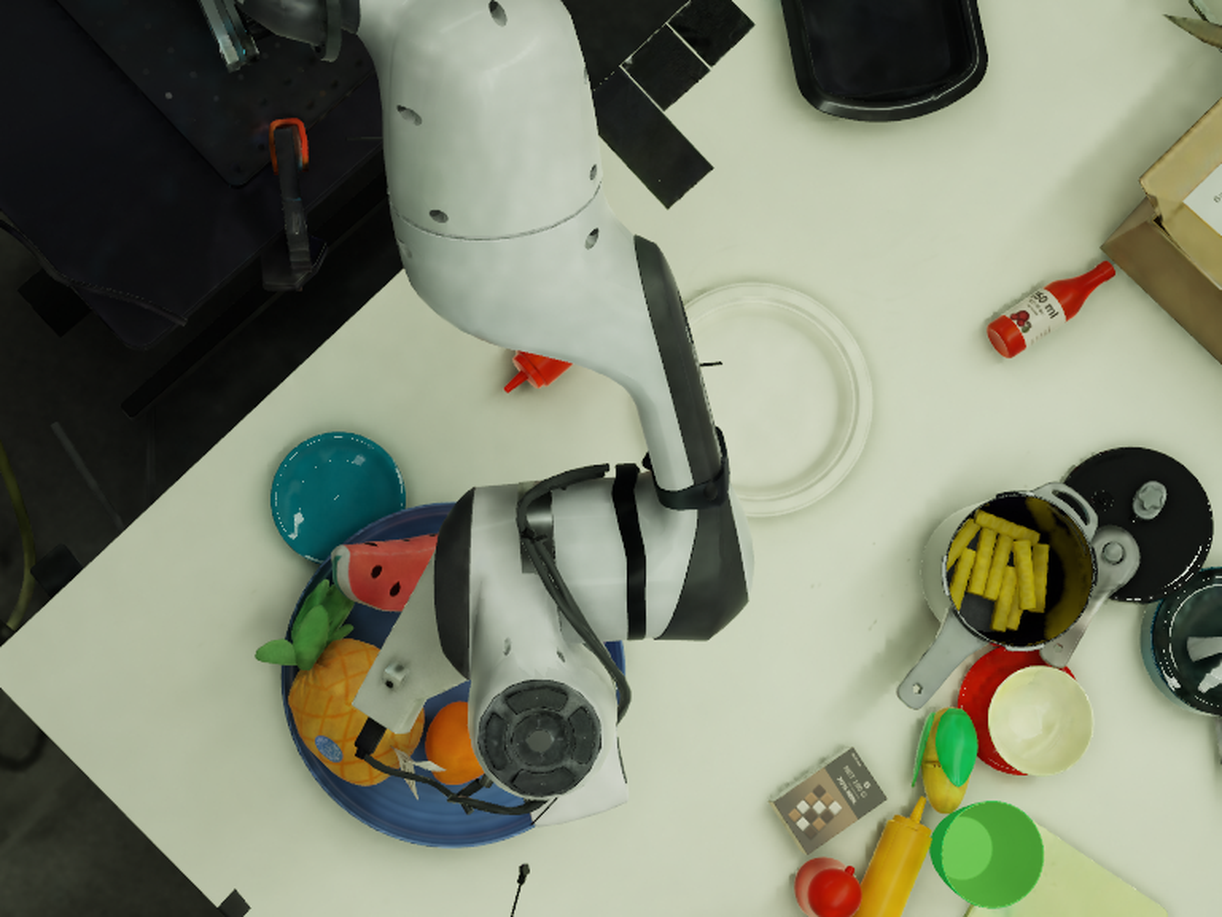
Q: Would the small cream bowl @ (1033, 717) make it through a 0.04 meters-wide passage?
A: no
Q: I need the width of the green cup @ (995, 842). I need it in m.
A: 0.08
Q: From the camera, how far is the green cup @ (995, 842)? I need it in m.
A: 1.68
